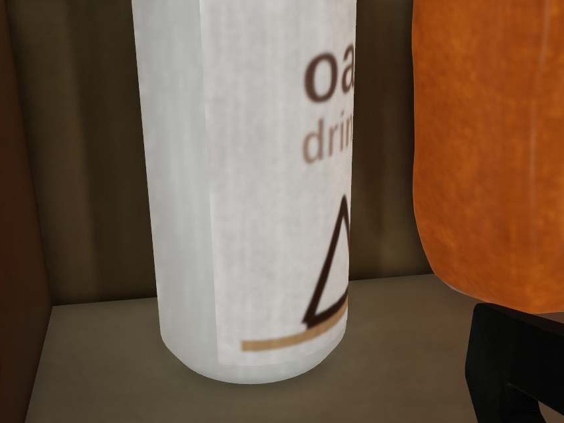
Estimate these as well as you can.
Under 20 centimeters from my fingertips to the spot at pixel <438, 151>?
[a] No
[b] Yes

[b]

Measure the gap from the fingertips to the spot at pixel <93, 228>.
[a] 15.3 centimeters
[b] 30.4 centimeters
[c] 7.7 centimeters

[a]

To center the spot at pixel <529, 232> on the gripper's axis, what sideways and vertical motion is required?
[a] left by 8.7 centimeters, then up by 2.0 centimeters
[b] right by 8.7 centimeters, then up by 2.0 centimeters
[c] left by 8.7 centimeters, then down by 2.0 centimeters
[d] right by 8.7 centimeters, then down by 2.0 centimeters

[d]

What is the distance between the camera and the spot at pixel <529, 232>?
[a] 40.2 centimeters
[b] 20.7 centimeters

[b]

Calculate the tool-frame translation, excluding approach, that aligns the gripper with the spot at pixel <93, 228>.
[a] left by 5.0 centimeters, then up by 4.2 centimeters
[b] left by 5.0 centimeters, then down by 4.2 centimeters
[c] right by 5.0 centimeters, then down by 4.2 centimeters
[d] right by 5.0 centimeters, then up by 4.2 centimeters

[b]

